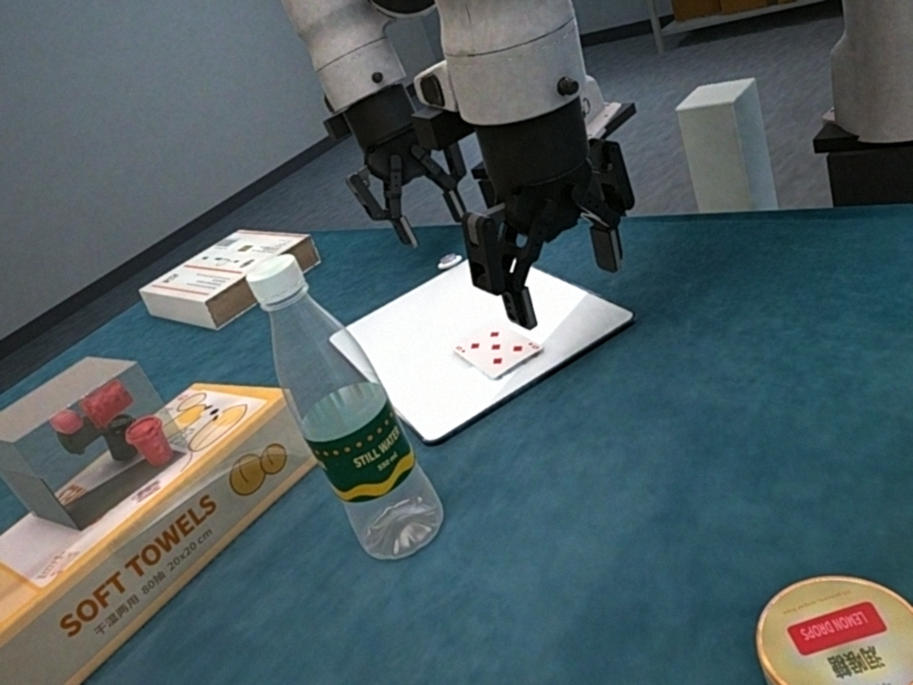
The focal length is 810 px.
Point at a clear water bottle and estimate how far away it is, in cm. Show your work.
Pixel: (310, 369)
Endpoints: (306, 443), (391, 401)
Span in the image = sqrt((391 - 306)^2 + (443 - 401)^2) = 95 px
Actual span ≈ 6.0 cm
Distance from the camera = focal length * actual span / span in the image = 810 * 6.0 / 95 = 51.2 cm
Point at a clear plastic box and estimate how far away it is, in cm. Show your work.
Pixel: (107, 427)
Endpoints: (11, 490), (159, 396)
Span in the image = sqrt((159 - 11)^2 + (490 - 396)^2) = 175 px
Actual span ≈ 13.4 cm
Distance from the camera = focal length * actual span / span in the image = 810 * 13.4 / 175 = 62.0 cm
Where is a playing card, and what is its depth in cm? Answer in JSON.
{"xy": [479, 350], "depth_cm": 74.1}
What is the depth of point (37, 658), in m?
0.537
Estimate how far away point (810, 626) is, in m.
0.381
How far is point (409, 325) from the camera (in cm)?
85.0
